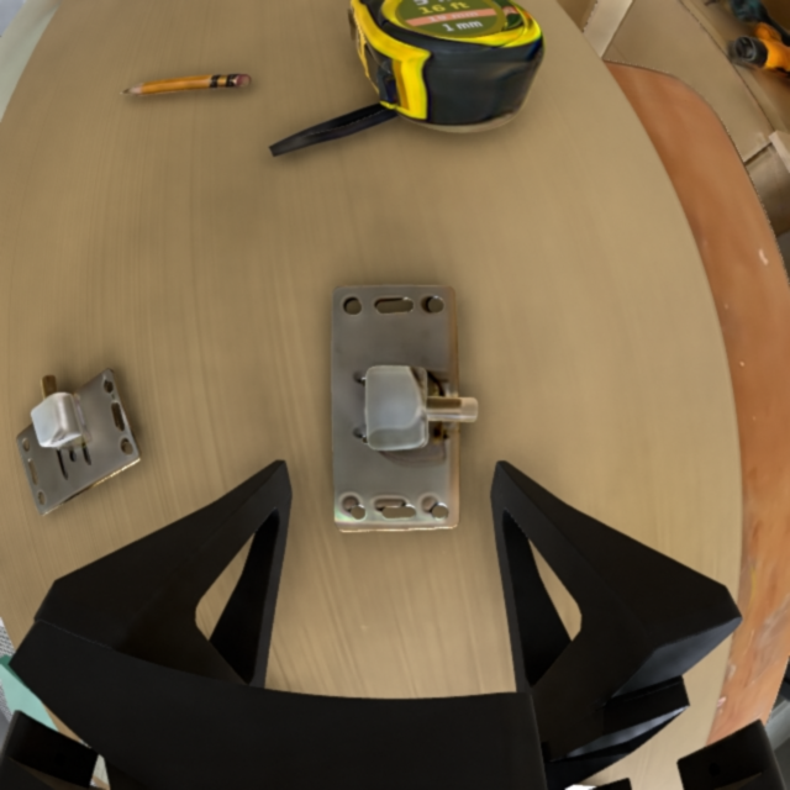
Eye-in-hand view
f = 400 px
From fingertips to the yellow tape measure, what's the distance?
A) 139 cm
B) 63 cm
C) 13 cm
D) 29 cm
=> C) 13 cm
Is the point at (659, 291) on the gripper's right or left side?
A) left
B) right
=> B) right
Relative to the hand, does the point at (686, 330) fall on the left or right?
A) left
B) right
=> B) right
left shift needed to align gripper with the yellow pencil?
A) No
B) Yes
=> B) Yes
Using the camera on the wrist, should the hand be nudged up or down to point right at the point at (723, 357)?
A) down
B) up
=> B) up
how far is the point at (723, 357) off the gripper centerline, left or right?
A) 14 cm right
B) 14 cm left
=> A) 14 cm right
What's the distance to the yellow pencil from the camera position?
A) 8 cm
B) 12 cm
=> B) 12 cm
